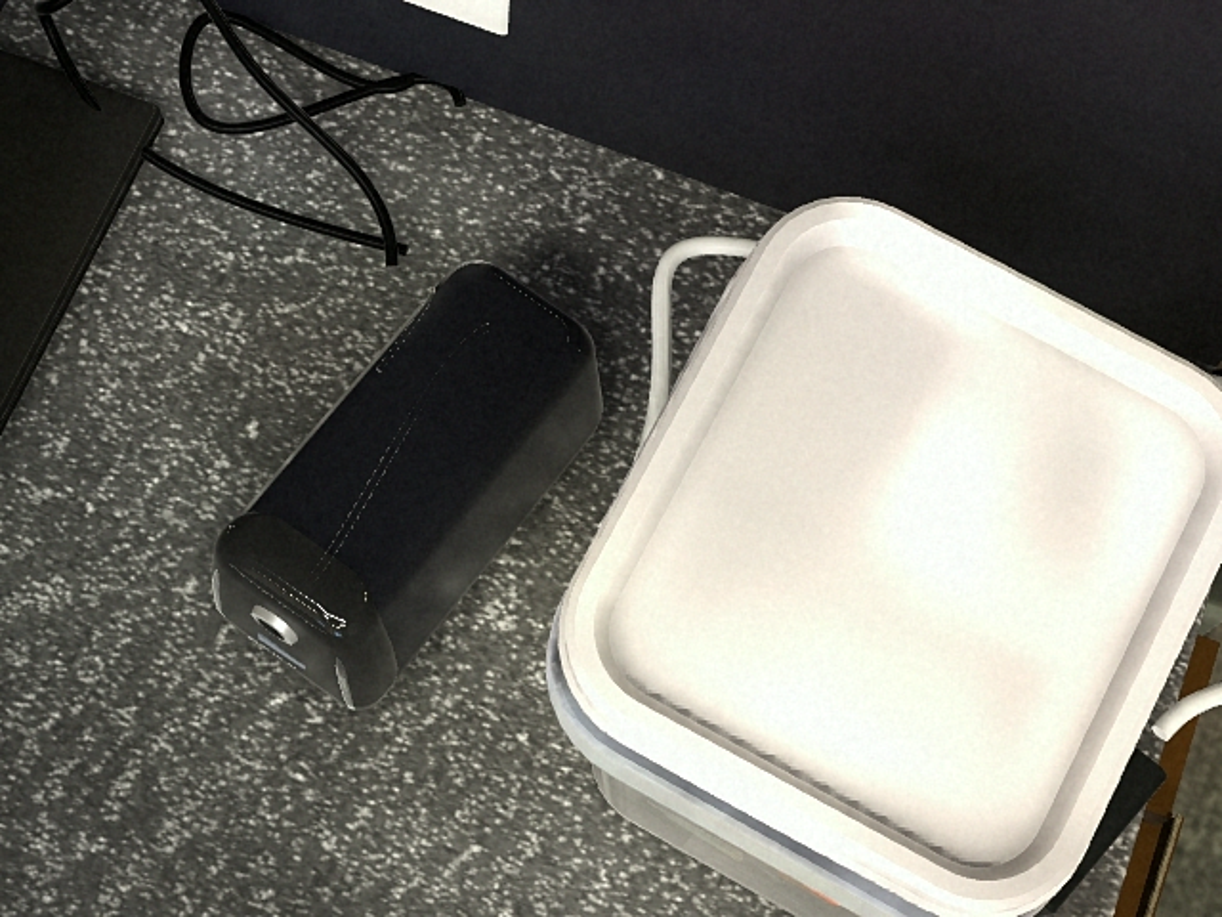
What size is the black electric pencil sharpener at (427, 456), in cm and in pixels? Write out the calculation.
True span ≈ 17.6 cm
Endpoints: (271, 653), (549, 304)
Span in pixels = √((549 - 271)² + (653 - 304)²) = 446 px
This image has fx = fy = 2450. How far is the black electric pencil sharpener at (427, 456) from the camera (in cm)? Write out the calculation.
Depth = focal length · true span / span in pixels = 2450 · 17.6 / 446 = 96.7 cm
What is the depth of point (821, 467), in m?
0.798
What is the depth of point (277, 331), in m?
1.054
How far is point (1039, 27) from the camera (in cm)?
86.0
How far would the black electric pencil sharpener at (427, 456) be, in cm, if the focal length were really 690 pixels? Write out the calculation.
Depth = focal length · true span / span in pixels = 690 · 17.6 / 446 = 27.2 cm
